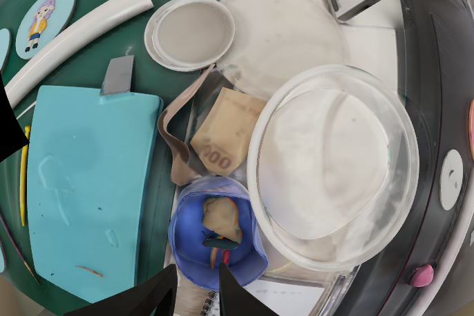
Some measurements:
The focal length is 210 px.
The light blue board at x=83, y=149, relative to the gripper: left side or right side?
left
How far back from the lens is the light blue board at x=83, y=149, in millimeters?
144 millimetres
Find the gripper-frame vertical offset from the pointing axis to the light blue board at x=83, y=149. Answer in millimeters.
65 millimetres up
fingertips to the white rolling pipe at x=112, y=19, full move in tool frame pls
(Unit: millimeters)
75 millimetres to the left, 172 millimetres up, 53 millimetres forward
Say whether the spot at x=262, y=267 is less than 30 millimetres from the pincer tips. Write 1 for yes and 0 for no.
0
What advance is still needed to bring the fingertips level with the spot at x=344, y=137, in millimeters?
29 millimetres
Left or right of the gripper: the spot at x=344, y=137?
right
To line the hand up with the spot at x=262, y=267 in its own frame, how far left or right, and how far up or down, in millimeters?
43 millimetres to the right, 19 millimetres down
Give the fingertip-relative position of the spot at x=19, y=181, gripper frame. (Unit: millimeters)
206 millimetres to the left, 33 millimetres up, 53 millimetres forward
